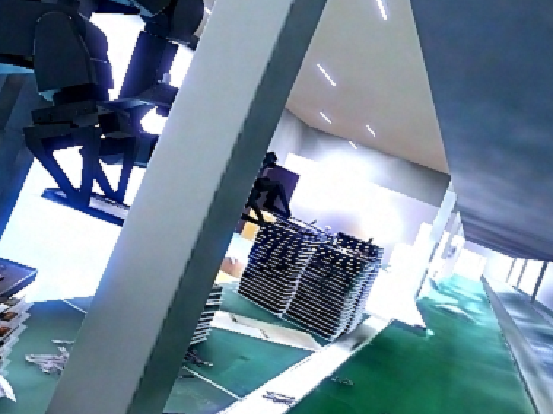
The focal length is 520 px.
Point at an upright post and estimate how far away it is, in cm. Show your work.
Position in the image: (210, 171)
Opposite edges: (152, 153), (250, 193)
Span in pixels = sqrt((250 - 152)**2 + (193 - 153)**2) = 106 px
Actual span ~ 6.6 cm
Distance = focal length * actual span / span in pixels = 520 * 6.6 / 106 = 32.4 cm
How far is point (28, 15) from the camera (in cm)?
53.4
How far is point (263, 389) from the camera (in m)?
0.719
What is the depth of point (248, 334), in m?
0.930
